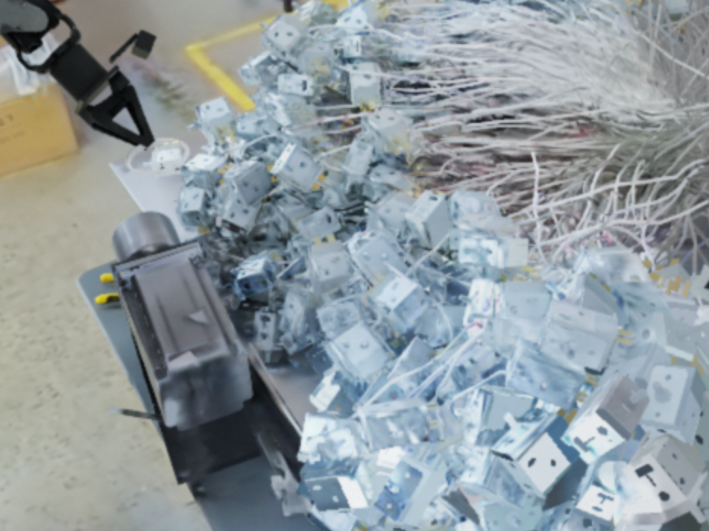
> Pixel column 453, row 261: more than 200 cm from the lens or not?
no
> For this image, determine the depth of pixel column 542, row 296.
67.4 cm
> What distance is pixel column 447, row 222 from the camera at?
93.6 cm
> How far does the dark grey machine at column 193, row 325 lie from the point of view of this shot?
89.5 cm
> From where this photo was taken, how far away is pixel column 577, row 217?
103.3 cm
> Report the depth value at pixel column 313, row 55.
112.0 cm
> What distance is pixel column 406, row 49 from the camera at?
118.6 cm
